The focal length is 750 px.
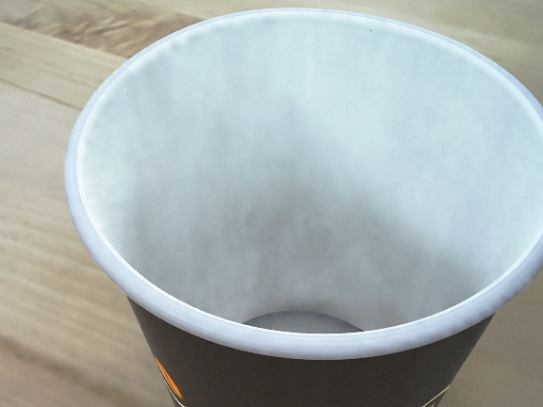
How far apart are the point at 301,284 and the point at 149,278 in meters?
0.060

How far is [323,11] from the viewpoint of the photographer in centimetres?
16.6

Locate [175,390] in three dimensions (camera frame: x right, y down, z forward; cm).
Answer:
(-2.0, 3.9, 15.5)

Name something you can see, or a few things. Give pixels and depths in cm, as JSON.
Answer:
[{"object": "brown cup", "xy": [406, 239], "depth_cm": 19.3}]

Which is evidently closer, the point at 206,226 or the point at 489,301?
the point at 489,301

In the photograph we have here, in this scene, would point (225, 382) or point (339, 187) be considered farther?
point (339, 187)

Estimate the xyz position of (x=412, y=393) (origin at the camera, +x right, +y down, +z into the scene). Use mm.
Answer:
(25, 34, 134)

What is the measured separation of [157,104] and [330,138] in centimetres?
4.7

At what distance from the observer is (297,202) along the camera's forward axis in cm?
20.1

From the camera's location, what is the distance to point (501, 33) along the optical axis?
0.349 meters

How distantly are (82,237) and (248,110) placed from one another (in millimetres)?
70

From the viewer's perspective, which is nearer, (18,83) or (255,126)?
(255,126)

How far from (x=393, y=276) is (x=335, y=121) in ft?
0.156

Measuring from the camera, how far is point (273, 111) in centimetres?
18.2

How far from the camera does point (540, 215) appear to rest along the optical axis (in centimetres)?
12.9

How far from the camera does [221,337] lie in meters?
0.108

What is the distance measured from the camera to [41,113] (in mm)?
310

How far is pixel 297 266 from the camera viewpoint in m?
0.217
